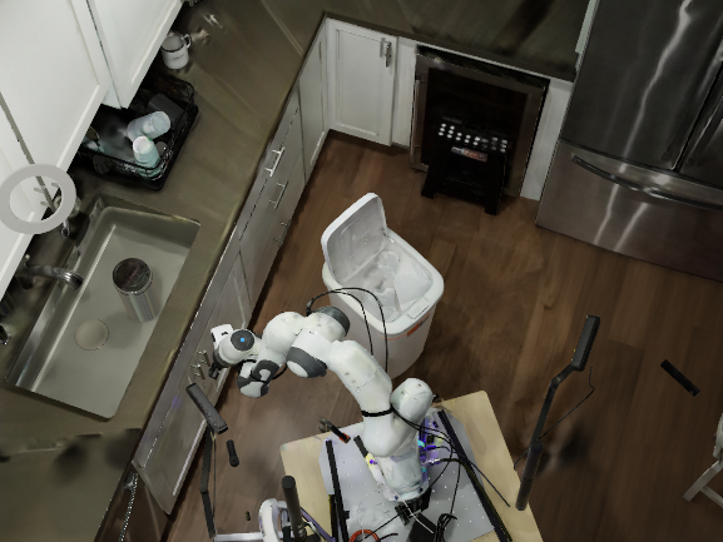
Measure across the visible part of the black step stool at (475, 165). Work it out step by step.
Physical size ≈ 29.5 cm
Edge pixels: (432, 154), (504, 173)
Size in the image = √((504 − 432)² + (173 − 154)²) = 74 px
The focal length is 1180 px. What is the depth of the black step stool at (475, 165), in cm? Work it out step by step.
Distance from the camera = focal length × physical size / size in the image = 1180 × 29.5 / 74 = 470.4 cm
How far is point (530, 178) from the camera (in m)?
4.763
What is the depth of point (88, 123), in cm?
328.4
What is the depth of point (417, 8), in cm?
419.9
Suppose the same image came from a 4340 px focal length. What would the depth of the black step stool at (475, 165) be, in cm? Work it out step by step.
Distance from the camera = focal length × physical size / size in the image = 4340 × 29.5 / 74 = 1730.1 cm
